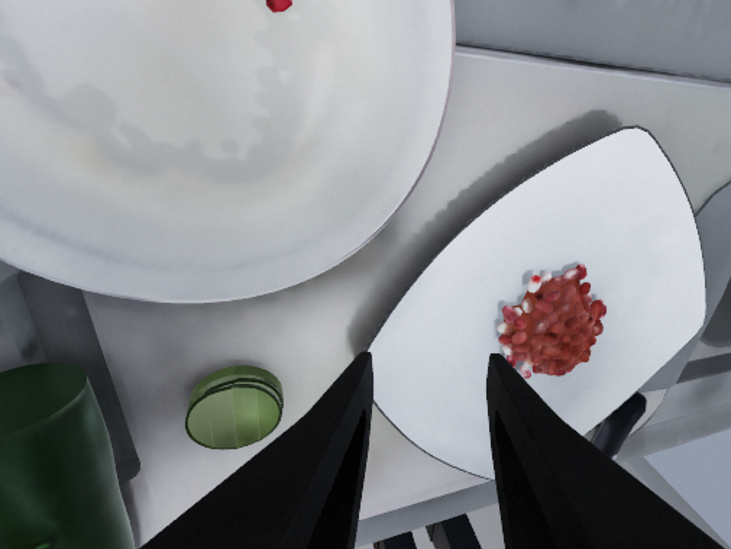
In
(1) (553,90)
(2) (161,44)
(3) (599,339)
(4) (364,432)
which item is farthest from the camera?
(3) (599,339)

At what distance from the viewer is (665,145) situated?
0.17 meters

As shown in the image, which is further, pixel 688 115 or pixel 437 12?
pixel 688 115

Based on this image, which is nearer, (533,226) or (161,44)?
(161,44)

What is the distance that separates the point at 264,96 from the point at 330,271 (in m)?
0.07

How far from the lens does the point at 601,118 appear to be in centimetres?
16.1

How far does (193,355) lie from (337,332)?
58 millimetres

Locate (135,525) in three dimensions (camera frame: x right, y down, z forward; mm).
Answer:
(-105, 118, 211)

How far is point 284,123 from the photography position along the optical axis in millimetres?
136

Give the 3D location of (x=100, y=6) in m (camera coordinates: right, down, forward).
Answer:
(-0.069, -0.072, 0.115)

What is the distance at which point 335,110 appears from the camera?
0.443 feet

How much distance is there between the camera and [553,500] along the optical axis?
2.20 inches

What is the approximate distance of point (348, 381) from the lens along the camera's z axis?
91mm

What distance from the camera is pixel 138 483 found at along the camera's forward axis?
0.654 feet

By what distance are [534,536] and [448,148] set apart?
0.429ft

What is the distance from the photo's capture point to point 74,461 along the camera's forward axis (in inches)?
5.86

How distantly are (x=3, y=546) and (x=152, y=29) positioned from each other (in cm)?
16.6
